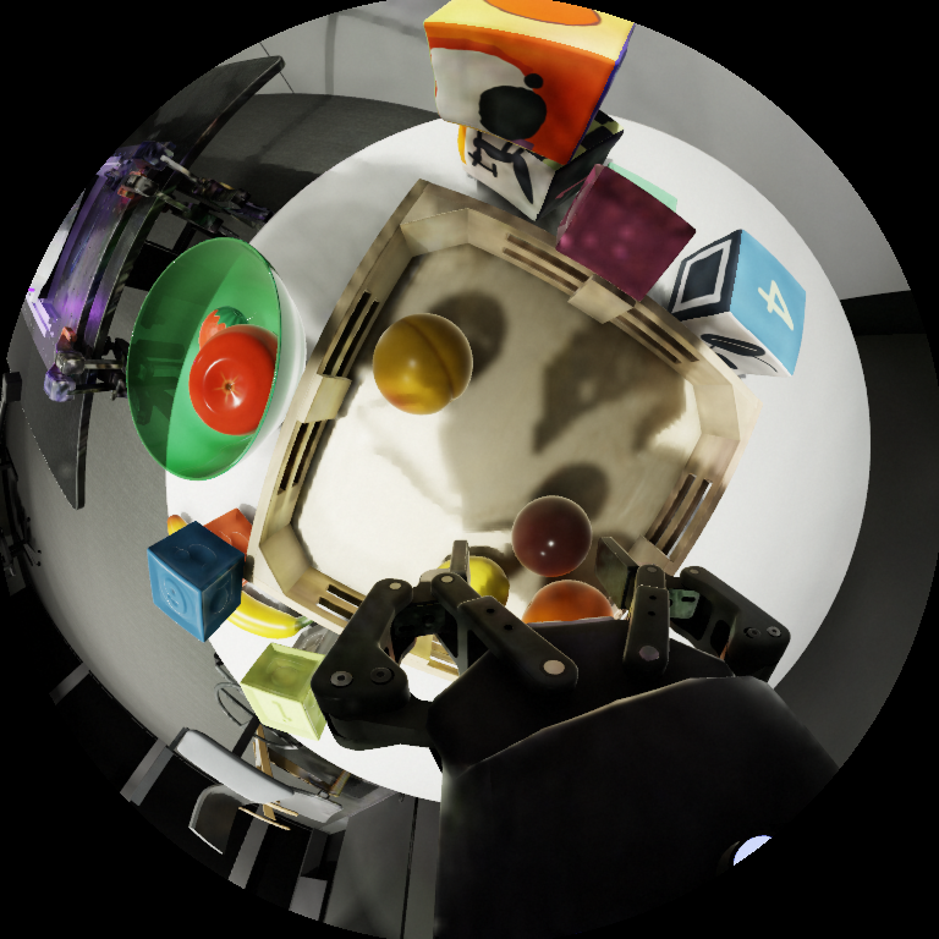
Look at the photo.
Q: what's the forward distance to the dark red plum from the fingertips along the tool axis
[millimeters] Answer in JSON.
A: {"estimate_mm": 26}
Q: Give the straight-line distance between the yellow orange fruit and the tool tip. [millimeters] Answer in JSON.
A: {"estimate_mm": 110}
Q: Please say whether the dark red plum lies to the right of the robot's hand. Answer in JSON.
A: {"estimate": true}
